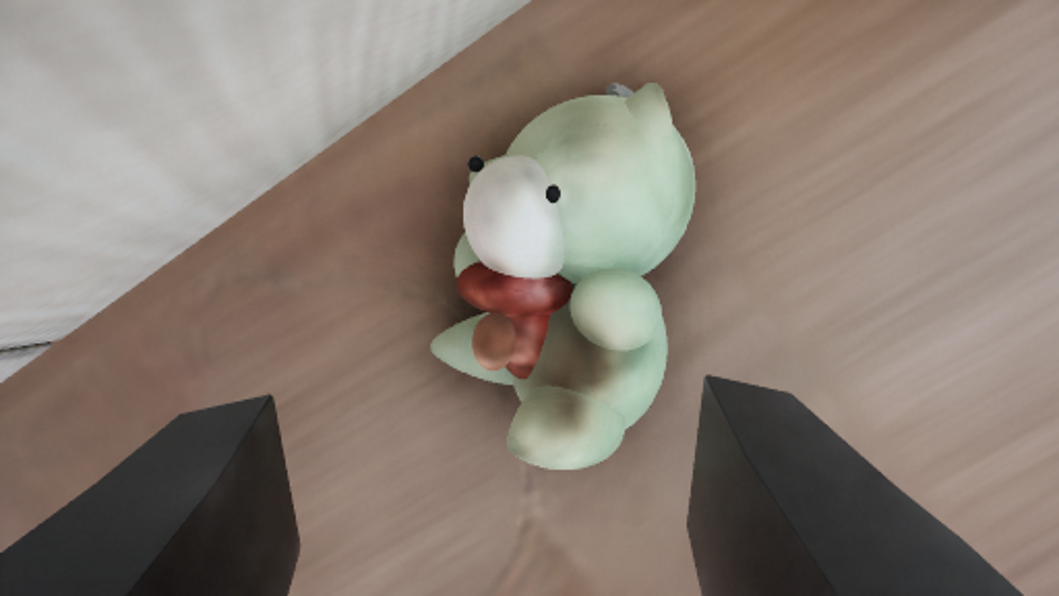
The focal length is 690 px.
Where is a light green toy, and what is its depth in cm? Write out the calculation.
Location: (530, 205)
Edges: (529, 463), (593, 95)
Apparent span = √((593 - 529)² + (463 - 95)²) = 374 px
Actual span ≈ 6.5 cm
Depth = focal length · actual span / apparent span = 690 · 6.5 / 374 = 12.0 cm
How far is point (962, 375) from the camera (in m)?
0.16
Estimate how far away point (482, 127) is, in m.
0.15
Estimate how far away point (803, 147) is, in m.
0.15
